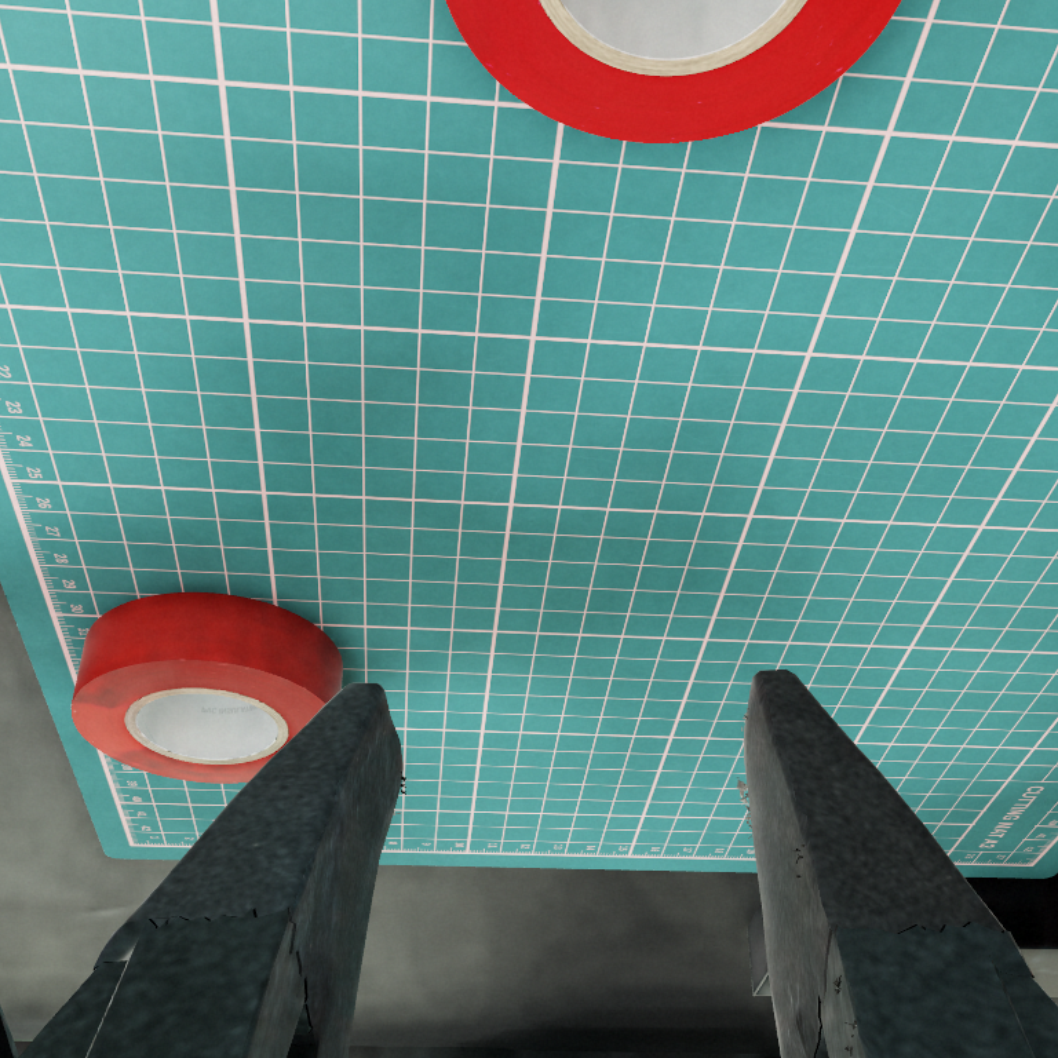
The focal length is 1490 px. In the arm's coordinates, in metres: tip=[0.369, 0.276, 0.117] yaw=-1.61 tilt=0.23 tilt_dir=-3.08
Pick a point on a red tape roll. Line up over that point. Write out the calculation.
Red tape roll: pixel (178, 696)
Spot straight below the gripper: (555, 19)
Gap right in the picture ≈ -0.092 m
Gap up in the picture ≈ -0.200 m
Picture right, in the arm's axes = (cos(yaw), sin(yaw)) = (cos(-1.61), sin(-1.61)) = (-0.039, -0.999)
Picture up, in the arm's axes = (-sin(yaw), cos(yaw)) = (0.999, -0.039)
Move = gap right × picture right + gap up × picture up = -0.092 × (-0.039, -0.999) + (-0.200) × (0.999, -0.039) = (-0.196, 0.100) m
Goal = tip + move = (0.369, 0.276) + (-0.196, 0.100) = (0.173, 0.376) m
Length of the move = √((-0.196)² + 0.100²) = 0.220 m
Lined up to begin with (within 0.02 m)? 0.220 ≥ 0.02, so no
